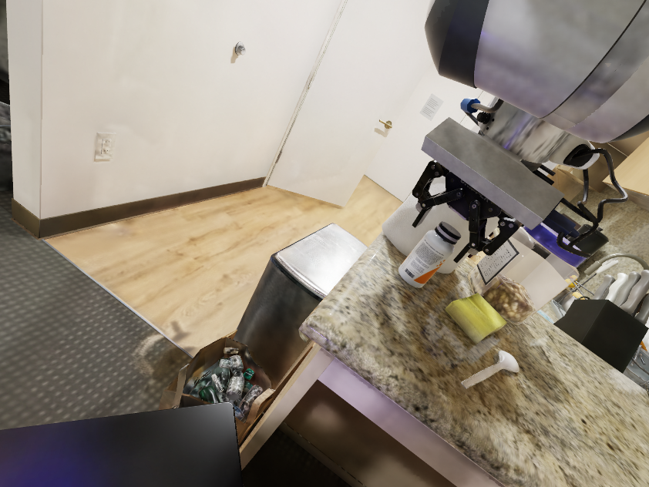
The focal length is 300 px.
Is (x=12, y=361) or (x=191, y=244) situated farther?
(x=191, y=244)

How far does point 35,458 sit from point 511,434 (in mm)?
492

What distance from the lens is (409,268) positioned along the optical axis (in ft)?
1.524

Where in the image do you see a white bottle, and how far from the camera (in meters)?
[440,243], 0.433 meters

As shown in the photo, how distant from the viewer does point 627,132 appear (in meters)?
0.184

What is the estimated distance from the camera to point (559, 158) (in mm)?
301

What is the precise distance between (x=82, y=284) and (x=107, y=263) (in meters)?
0.154

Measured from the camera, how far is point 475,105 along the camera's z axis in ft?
1.028

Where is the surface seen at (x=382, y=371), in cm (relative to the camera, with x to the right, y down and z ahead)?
(6.2, 13.5, 30.3)

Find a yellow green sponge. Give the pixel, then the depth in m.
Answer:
(479,324), 0.438 m

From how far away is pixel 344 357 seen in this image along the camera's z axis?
12.28 inches

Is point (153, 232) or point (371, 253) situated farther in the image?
point (153, 232)

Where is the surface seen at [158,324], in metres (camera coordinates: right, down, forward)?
(-0.668, 0.338, 1.281)

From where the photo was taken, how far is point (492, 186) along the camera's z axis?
266 millimetres

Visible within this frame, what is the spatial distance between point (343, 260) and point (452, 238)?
0.677 m

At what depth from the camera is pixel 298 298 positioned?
90.5 cm

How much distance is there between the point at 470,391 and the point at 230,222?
1.941 metres

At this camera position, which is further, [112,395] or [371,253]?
[112,395]

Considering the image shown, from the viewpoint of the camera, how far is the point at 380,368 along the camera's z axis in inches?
11.98
